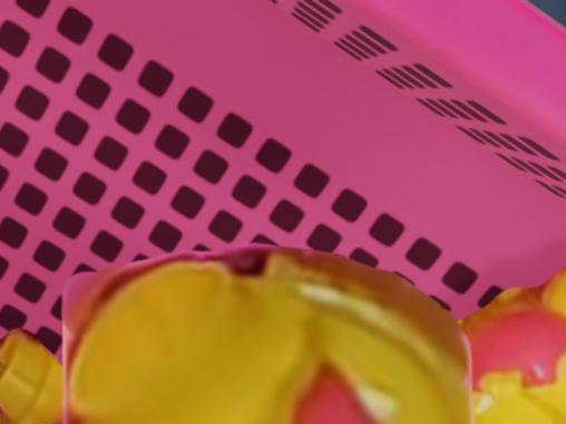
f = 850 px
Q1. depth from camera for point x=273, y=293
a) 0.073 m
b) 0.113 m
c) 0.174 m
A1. b

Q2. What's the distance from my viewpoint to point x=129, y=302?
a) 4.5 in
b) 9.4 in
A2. a

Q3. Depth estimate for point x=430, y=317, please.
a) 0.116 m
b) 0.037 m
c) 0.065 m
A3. a

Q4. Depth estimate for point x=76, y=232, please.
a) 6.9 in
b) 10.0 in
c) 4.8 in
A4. b

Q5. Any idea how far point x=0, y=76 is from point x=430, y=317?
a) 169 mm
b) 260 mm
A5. a

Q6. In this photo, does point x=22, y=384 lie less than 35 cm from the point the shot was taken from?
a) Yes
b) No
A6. a

